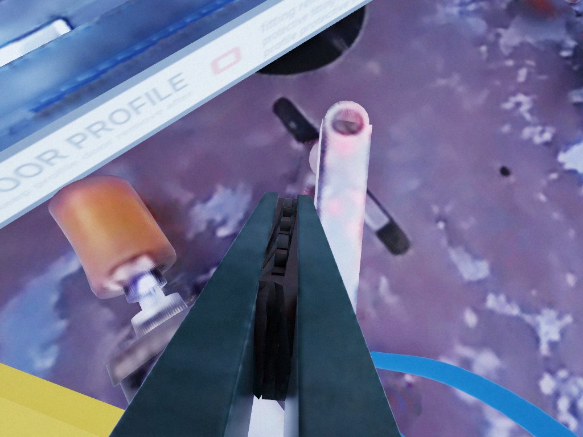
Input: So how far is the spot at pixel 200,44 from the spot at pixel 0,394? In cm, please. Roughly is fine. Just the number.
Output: 15
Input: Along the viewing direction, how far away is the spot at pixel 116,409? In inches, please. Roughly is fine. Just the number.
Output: 4
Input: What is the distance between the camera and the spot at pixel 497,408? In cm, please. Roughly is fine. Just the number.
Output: 6
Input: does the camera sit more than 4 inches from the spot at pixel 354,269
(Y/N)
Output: N
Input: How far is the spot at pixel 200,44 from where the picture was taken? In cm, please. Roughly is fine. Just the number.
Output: 10
